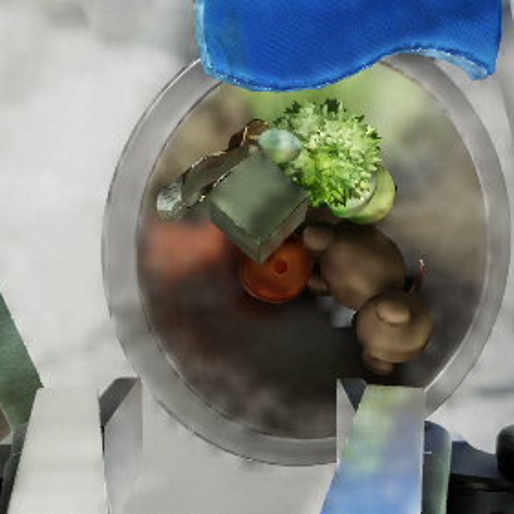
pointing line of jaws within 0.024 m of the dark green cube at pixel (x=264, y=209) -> No.
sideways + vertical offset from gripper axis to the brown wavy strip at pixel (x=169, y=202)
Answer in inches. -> 1 in to the left, then 2 in up.
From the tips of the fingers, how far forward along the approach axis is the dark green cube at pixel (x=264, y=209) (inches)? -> 5 in.
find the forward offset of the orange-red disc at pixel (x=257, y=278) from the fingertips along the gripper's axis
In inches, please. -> 5 in.
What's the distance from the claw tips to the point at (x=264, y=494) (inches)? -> 4 in.
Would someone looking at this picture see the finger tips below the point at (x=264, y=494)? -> No.
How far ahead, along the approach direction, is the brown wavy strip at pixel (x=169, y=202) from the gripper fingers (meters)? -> 0.11 m.
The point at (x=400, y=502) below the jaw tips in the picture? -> Yes.
